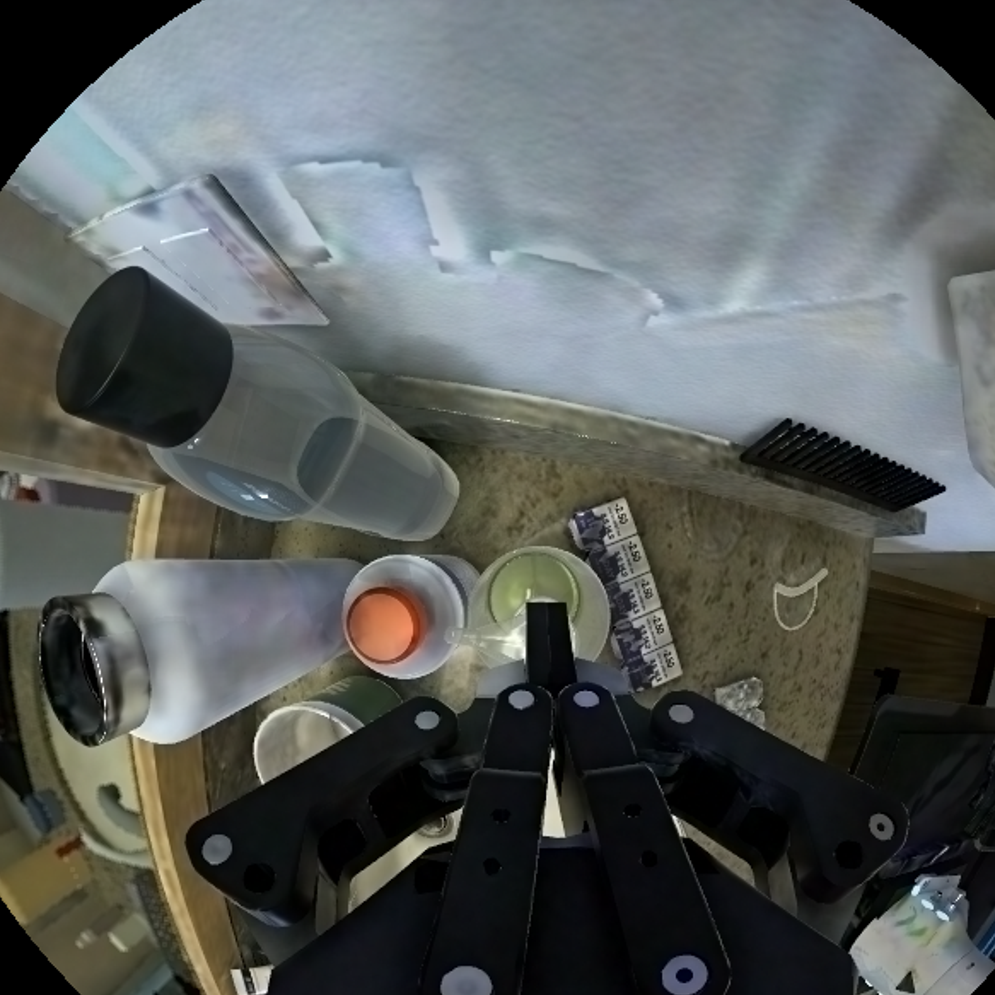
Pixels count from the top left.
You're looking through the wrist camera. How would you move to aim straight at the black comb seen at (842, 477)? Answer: Right by 20.2 centimeters / up by 2.4 centimeters.
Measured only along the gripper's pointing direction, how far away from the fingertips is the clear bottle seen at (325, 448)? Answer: 3.2 centimeters.
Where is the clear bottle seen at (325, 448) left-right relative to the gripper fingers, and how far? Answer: Left by 7.6 centimeters.
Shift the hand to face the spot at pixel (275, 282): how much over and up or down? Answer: Left by 11.7 centimeters / up by 12.3 centimeters.
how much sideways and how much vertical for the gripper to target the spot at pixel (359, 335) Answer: Left by 9.7 centimeters / up by 9.7 centimeters.
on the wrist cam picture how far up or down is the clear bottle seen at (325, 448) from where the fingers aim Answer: Up by 5.1 centimeters.
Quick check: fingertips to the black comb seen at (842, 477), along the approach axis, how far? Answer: 12.2 centimeters.
